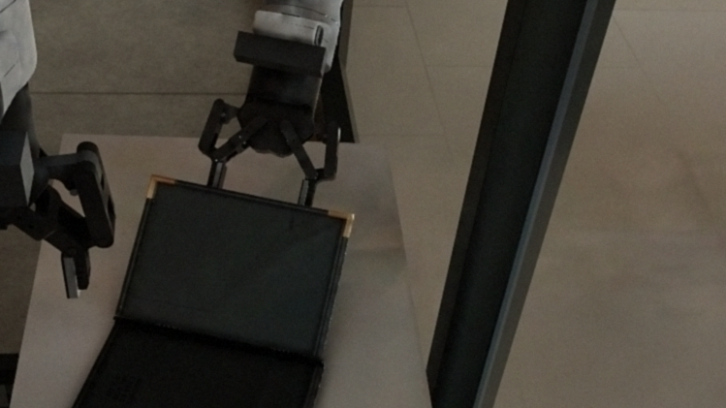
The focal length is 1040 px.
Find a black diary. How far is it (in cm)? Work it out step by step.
Pixel: (231, 366)
Edges: (115, 310), (322, 355)
Apparent size = √((322 - 115)² + (355 - 310)²) = 212 px
Actual size ≈ 21.4 cm
Distance from the camera = focal length · actual size / apparent size = 1040 · 21.4 / 212 = 105.0 cm
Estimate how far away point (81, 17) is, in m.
2.82
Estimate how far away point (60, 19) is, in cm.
280.9
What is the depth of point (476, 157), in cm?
108.1
